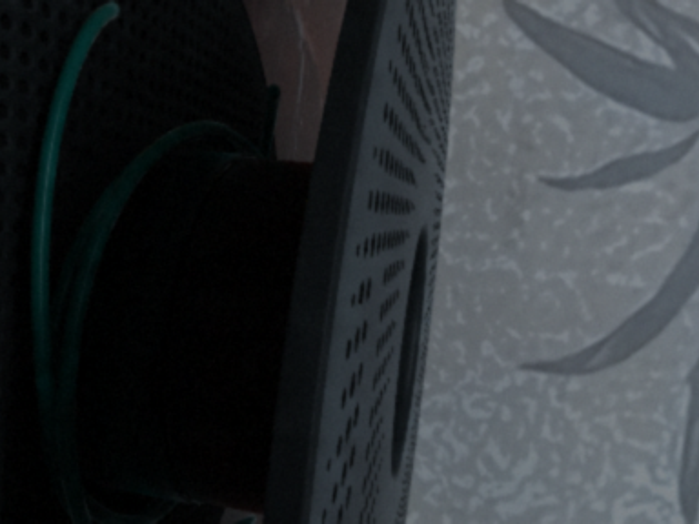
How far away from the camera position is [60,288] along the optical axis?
0.353ft

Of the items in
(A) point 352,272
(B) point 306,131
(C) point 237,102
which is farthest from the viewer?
(B) point 306,131

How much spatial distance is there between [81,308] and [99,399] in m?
0.02

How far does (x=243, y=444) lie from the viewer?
0.11m

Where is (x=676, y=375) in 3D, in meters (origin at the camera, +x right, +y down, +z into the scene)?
(0.212, 0.074, 0.411)

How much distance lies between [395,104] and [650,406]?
0.41 m

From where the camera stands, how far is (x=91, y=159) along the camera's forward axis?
0.401 ft

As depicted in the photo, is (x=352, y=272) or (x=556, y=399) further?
(x=556, y=399)

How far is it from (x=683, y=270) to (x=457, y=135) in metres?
0.17

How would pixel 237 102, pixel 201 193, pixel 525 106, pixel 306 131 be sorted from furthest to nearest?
1. pixel 525 106
2. pixel 306 131
3. pixel 237 102
4. pixel 201 193

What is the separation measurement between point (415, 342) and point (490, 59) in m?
0.29

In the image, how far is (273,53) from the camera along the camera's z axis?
232 mm

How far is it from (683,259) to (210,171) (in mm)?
365

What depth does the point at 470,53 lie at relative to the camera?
1.339 feet

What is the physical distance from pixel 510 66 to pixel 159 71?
31.2 cm

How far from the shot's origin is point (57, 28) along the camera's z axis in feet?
0.35

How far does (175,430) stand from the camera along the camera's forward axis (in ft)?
0.38

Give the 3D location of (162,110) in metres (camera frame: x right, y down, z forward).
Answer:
(-0.044, -0.036, 0.148)

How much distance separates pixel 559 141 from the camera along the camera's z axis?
407 millimetres

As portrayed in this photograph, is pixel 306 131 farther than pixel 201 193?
Yes

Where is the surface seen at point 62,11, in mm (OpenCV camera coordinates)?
(-51, -44, 110)

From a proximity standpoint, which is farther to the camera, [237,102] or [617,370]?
[617,370]

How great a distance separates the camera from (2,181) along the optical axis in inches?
3.91
